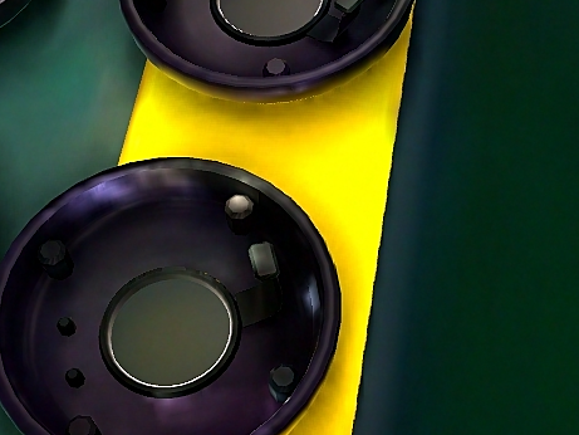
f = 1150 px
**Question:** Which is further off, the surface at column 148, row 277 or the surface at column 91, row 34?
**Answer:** surface at column 91, row 34

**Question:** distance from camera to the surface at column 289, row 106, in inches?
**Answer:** 6.5

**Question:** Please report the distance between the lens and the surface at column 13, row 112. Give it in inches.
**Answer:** 6.6

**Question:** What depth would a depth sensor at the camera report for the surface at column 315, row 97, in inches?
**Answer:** 6.5

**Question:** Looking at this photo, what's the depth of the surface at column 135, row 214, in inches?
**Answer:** 6.0

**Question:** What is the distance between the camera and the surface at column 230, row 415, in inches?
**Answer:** 5.5

